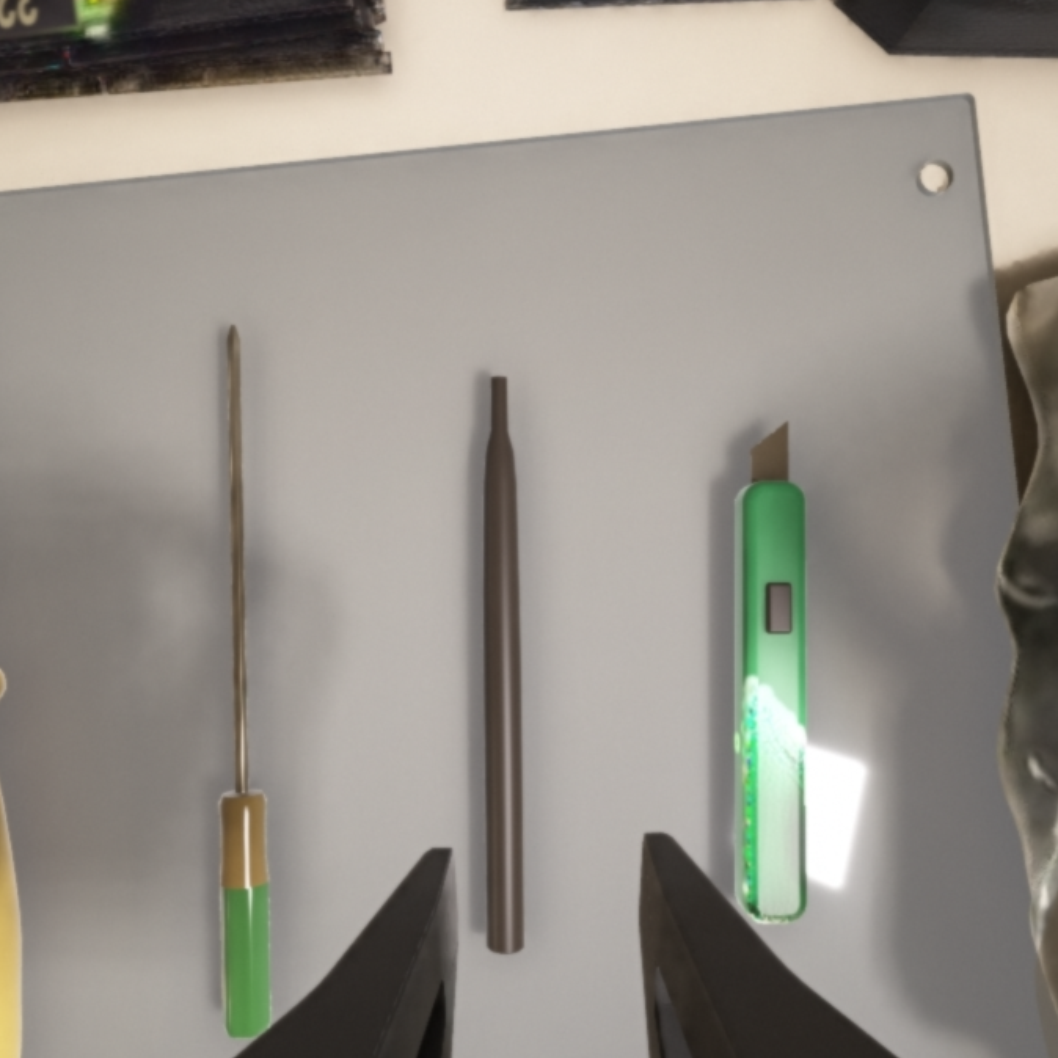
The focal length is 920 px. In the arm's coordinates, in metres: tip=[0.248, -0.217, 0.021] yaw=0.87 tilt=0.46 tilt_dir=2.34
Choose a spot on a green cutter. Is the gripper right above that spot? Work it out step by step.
Green cutter: at (777, 898)
Where the gripper would land: (522, 736)
Offset right in the picture ≈ 0.059 m
Offset up in the picture ≈ -0.035 m
Picture right, in the arm's axes = (cos(yaw), sin(yaw)) = (cos(0.87), sin(0.87)) = (0.645, 0.764)
Picture up, in the arm's axes = (-sin(yaw), cos(yaw)) = (-0.764, 0.645)
Move = offset right × picture right + offset up × picture up = 0.059 × (0.645, 0.764) + (-0.035) × (-0.764, 0.645) = (0.065, 0.023) m
Goal = tip + move = (0.248, -0.217) + (0.065, 0.023) = (0.313, -0.194) m
Length of the move = √(0.065² + 0.023²) = 0.069 m
Lined up (within 0.02 m)? 0.069 ≥ 0.02, so no
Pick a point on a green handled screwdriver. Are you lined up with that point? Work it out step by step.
Green handled screwdriver: at (245, 859)
Where the gripper would land: (522, 736)
Offset right in the picture ≈ -0.065 m
Offset up in the picture ≈ -0.026 m
Picture right, in the arm's axes = (cos(yaw), sin(yaw)) = (cos(0.87), sin(0.87)) = (0.645, 0.764)
Picture up, in the arm's axes = (-sin(yaw), cos(yaw)) = (-0.764, 0.645)
Move = offset right × picture right + offset up × picture up = -0.065 × (0.645, 0.764) + (-0.026) × (-0.764, 0.645) = (-0.022, -0.066) m
Goal = tip + move = (0.248, -0.217) + (-0.022, -0.066) = (0.226, -0.283) m
Length of the move = √((-0.022)² + (-0.066)²) = 0.070 m
Lined up (within 0.02 m)? 0.070 ≥ 0.02, so no
